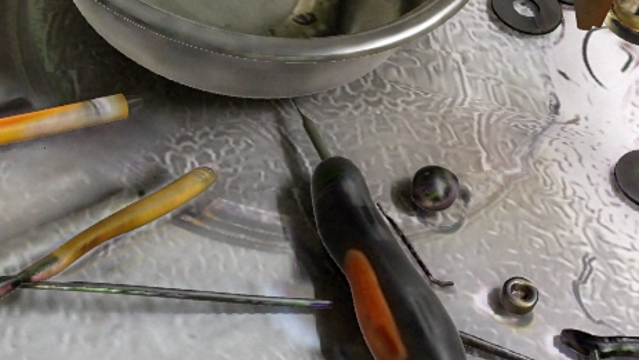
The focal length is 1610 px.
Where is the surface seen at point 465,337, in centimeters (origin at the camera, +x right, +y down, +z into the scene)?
(3.9, 4.2, 42.6)

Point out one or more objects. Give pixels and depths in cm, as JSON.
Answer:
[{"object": "orange black screwdriver", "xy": [359, 231], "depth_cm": 43.0}]

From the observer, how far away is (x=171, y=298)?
1.379 feet

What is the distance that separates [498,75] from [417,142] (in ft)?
0.141

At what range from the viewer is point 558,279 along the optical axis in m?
0.451

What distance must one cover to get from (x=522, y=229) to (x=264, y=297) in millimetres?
85

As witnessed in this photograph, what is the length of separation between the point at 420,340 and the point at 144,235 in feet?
0.267

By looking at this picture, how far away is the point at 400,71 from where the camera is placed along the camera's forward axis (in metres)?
0.492

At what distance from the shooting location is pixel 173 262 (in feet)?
1.404

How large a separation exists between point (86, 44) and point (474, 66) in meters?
0.119

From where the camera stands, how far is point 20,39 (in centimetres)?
46.9

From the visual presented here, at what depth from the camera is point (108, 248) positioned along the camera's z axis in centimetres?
42.7

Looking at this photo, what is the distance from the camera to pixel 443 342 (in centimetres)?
40.5

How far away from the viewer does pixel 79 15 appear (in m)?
0.480

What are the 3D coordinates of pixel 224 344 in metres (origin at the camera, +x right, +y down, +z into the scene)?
(-0.024, 0.042, 0.414)
